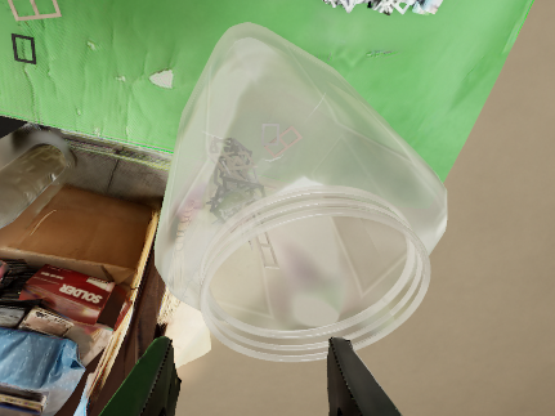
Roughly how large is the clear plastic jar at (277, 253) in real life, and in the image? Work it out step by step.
Physical span ~ 13.1 cm
Edge pixels: (230, 348), (358, 92)
Span in pixels = sqrt((358 - 230)**2 + (348 - 92)**2) = 286 px
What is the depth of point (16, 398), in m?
0.542
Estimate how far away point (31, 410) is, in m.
0.540
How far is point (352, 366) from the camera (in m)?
0.076
